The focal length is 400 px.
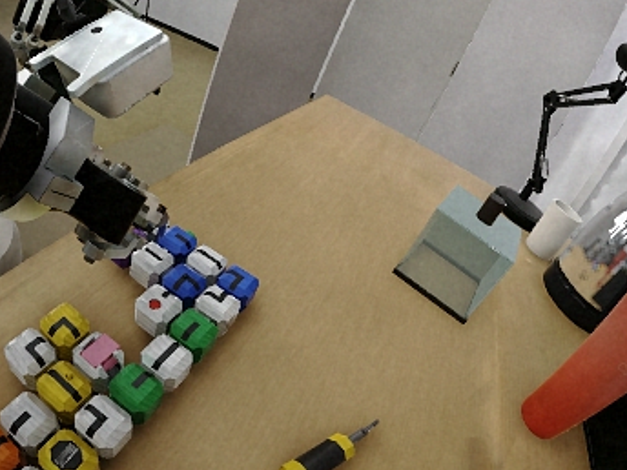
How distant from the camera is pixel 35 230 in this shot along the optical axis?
112.8 cm

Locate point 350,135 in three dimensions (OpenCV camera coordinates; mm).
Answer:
(71, -187, 739)

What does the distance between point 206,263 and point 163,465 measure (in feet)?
0.529

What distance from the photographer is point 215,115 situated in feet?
4.187

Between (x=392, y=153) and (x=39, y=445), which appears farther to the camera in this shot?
(x=392, y=153)

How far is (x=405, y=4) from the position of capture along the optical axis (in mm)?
1080

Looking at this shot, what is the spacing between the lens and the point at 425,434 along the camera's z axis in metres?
0.297

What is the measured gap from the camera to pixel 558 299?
21.13 inches

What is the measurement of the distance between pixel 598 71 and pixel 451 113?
0.505 m

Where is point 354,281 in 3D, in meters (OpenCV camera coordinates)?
(0.043, 0.049, 0.418)

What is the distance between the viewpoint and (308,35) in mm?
1193

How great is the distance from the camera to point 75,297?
26.9 centimetres

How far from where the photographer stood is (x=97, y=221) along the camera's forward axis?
14.5 cm

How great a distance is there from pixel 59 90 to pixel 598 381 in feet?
1.542

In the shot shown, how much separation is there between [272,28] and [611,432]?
4.168 feet

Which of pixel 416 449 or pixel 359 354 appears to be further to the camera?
pixel 359 354

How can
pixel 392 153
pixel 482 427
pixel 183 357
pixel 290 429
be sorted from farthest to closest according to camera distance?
1. pixel 392 153
2. pixel 482 427
3. pixel 290 429
4. pixel 183 357
